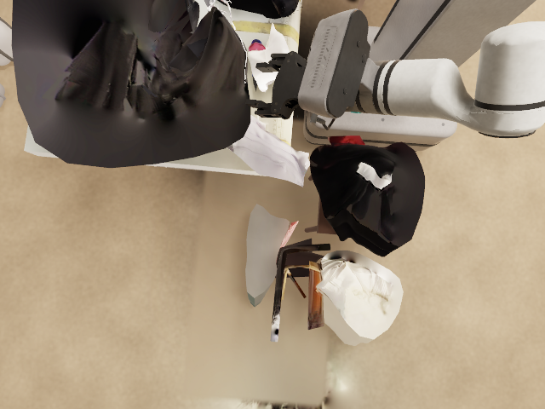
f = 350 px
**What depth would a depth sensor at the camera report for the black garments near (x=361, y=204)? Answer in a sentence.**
In camera coordinates, the black garments near (x=361, y=204) have a depth of 94.0 centimeters.

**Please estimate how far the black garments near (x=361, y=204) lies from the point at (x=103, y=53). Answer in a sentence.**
The actual distance between the black garments near (x=361, y=204) and the point at (x=103, y=53) is close to 68.0 centimeters.

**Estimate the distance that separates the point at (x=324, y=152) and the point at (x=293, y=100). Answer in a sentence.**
The distance of the point at (x=324, y=152) from the point at (x=293, y=100) is about 58.0 centimeters.

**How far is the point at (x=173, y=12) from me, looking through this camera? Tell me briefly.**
The point at (x=173, y=12) sits 59.6 centimeters from the camera.

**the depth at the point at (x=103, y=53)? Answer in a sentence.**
From the viewpoint of this photo, the point at (x=103, y=53) is 57.2 centimeters away.

